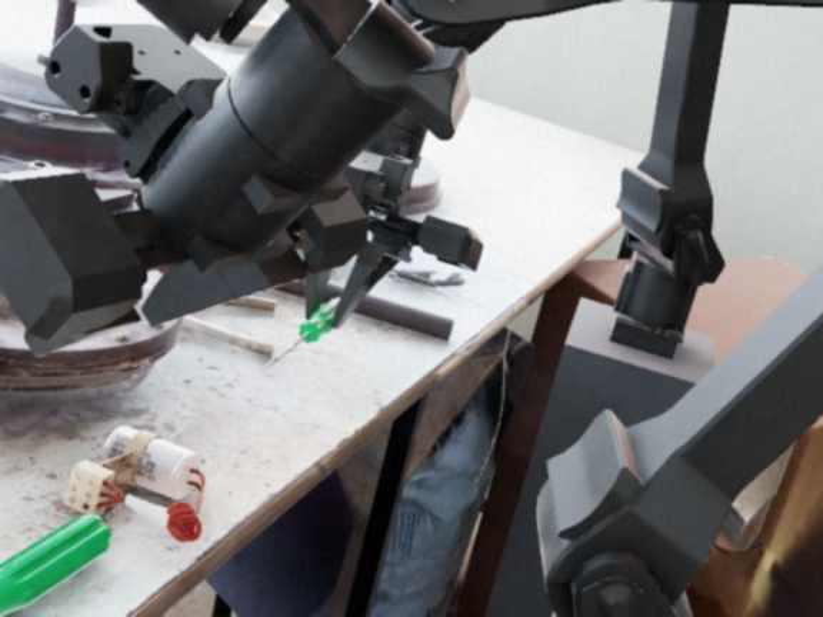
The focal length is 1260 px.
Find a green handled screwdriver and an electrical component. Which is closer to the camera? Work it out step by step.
Green handled screwdriver: pixel (40, 577), depth ≈ 60.5 cm
Electrical component: pixel (130, 447), depth ≈ 72.0 cm
Depths: 60.5 < 72.0
Closer to the camera: green handled screwdriver
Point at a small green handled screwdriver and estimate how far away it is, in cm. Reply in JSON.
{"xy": [310, 330], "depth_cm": 92.2}
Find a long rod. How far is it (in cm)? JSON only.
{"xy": [392, 309], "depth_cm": 104.6}
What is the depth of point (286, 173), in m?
0.481
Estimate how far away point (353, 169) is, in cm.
86.8
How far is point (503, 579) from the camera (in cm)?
121.6
